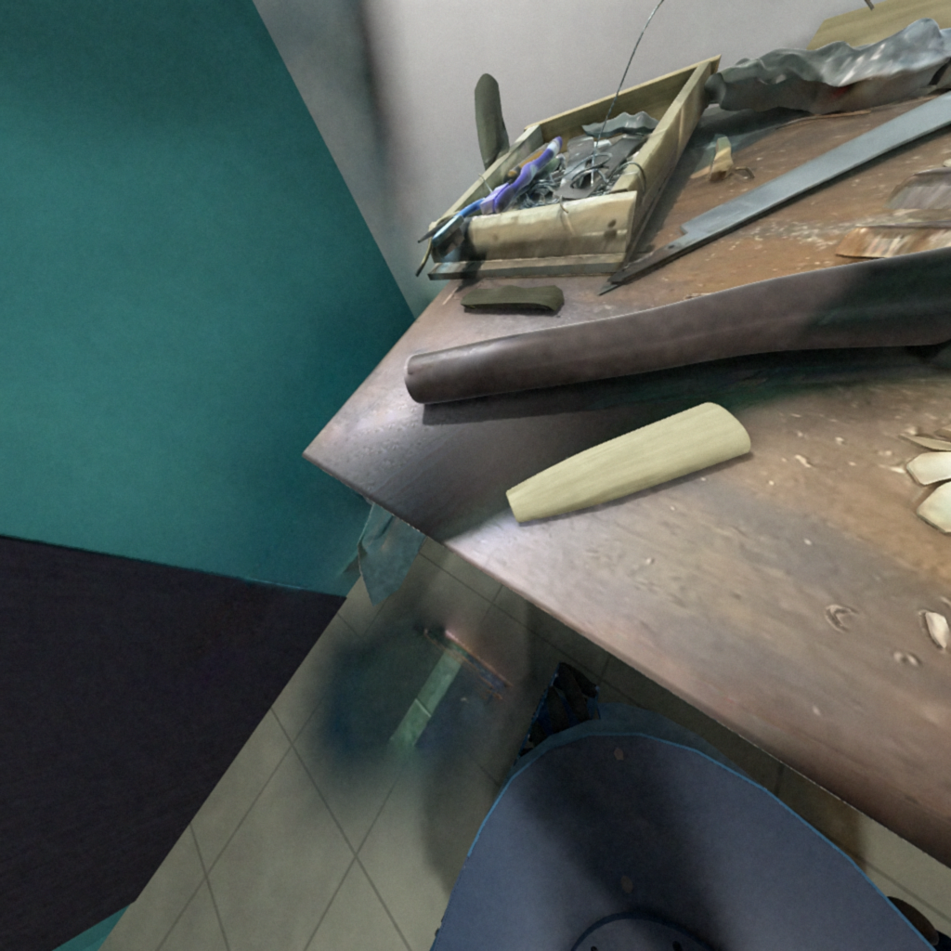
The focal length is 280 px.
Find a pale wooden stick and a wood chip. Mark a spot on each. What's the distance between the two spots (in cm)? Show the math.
Pale wooden stick: at (685, 441), depth ≈ 10.6 cm
Wood chip: at (930, 466), depth ≈ 8.6 cm
Offset in the image plane ≈ 6.2 cm
Depth offset = 10.6 - 8.6 = 2.0 cm
Distance = √(offset in the image plane² + depth offset²) = √(6.2² + 2.0²) = 6.5 cm
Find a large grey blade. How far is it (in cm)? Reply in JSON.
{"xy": [928, 111], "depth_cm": 16.0}
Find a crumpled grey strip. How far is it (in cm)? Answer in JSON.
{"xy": [793, 74], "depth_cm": 19.0}
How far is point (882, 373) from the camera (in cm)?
10.5
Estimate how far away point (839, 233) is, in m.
0.143
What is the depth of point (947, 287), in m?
0.087
